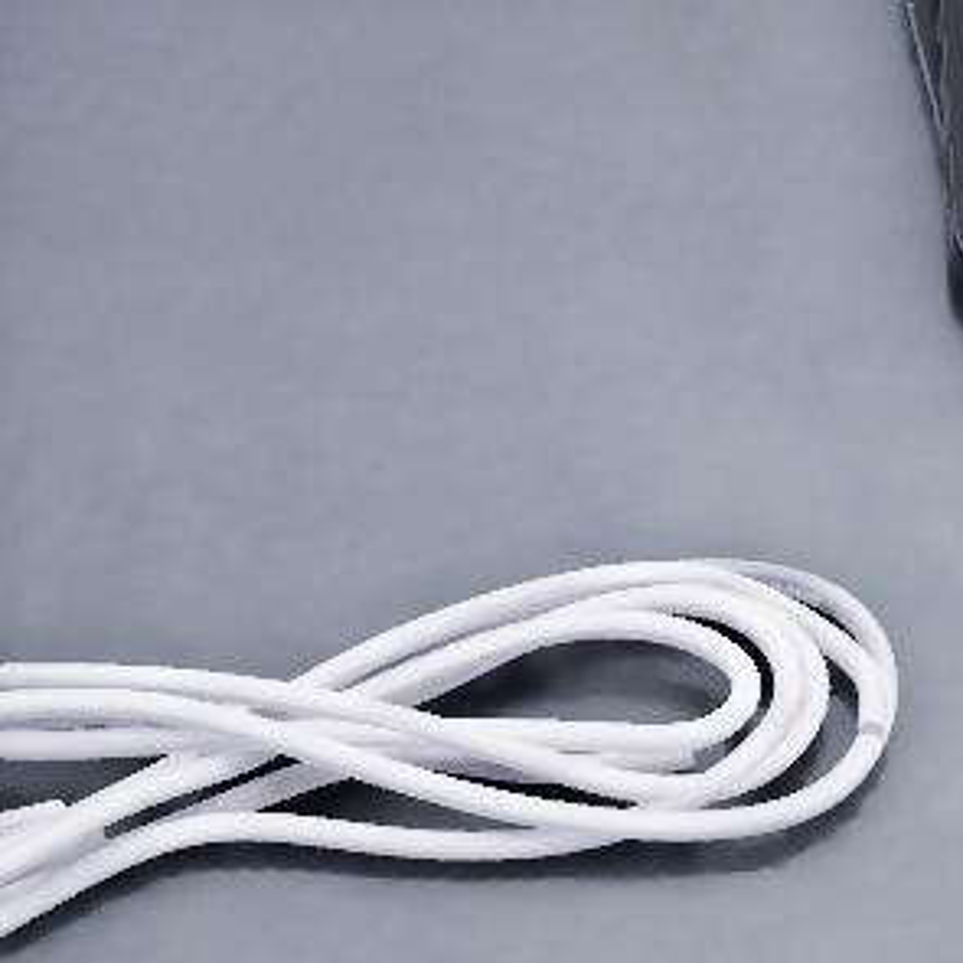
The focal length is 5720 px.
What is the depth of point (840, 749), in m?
0.855
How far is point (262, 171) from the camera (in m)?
0.910
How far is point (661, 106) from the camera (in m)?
0.921
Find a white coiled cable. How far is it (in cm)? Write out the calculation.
Position in the image: (151, 710)
Edge pixels: (133, 773), (894, 671)
Size in pixels = √((894 − 133)² + (773 − 671)²) = 768 px
Physical size ≈ 11.3 cm
Depth = focal length × physical size ÷ size in pixels = 5720 × 11.3 ÷ 768 = 84.2 cm
